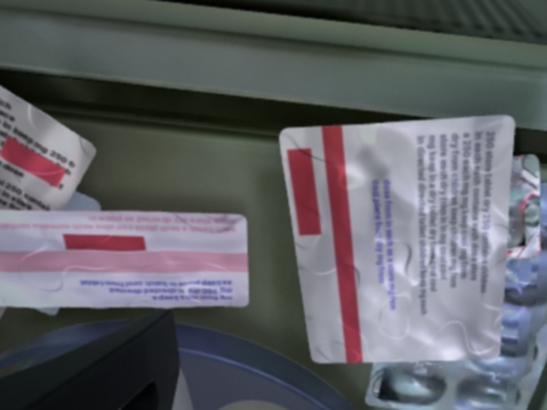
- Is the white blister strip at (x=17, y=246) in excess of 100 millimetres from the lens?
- Yes.
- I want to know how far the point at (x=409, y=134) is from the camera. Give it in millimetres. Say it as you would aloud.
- One hundred seventy-three millimetres.
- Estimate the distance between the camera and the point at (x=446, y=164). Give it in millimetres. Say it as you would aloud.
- One hundred seventy-six millimetres.
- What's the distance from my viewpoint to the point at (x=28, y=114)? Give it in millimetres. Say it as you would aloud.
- One hundred ninety-five millimetres.
